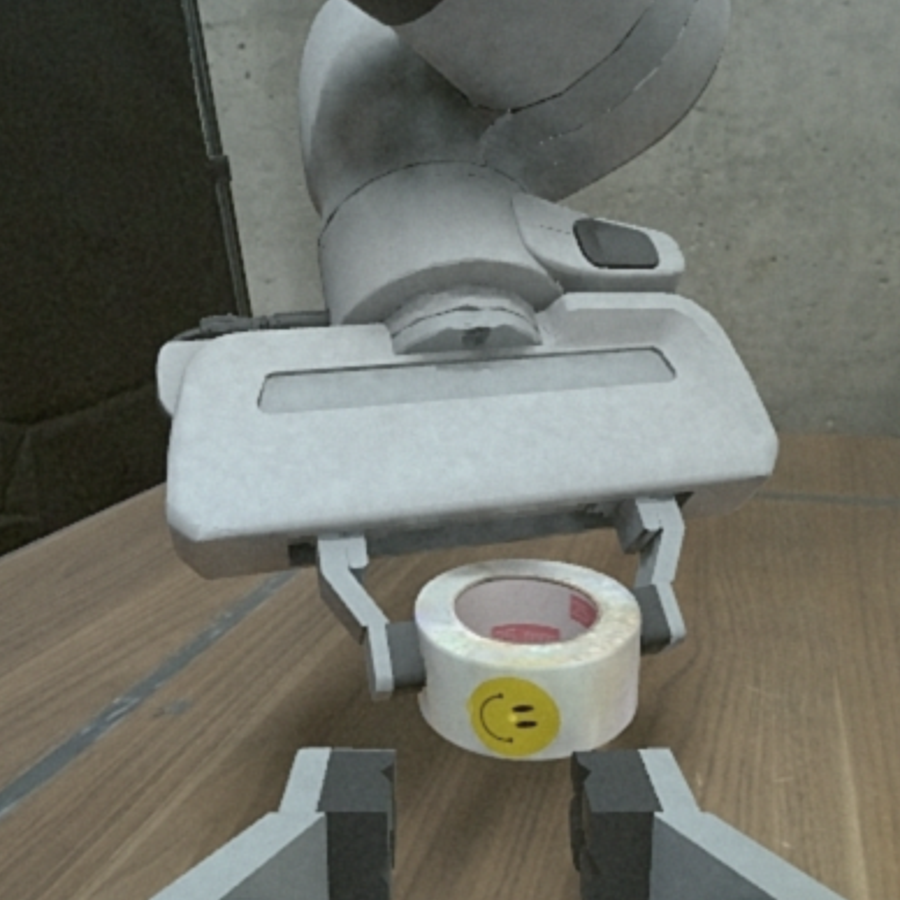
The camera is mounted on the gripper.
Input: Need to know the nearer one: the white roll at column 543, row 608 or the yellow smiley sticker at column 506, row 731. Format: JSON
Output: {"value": "yellow smiley sticker"}
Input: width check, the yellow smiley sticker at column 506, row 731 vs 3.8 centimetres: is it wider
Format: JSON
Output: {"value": false}
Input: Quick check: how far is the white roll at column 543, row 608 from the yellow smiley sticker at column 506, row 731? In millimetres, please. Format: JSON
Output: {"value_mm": 55}
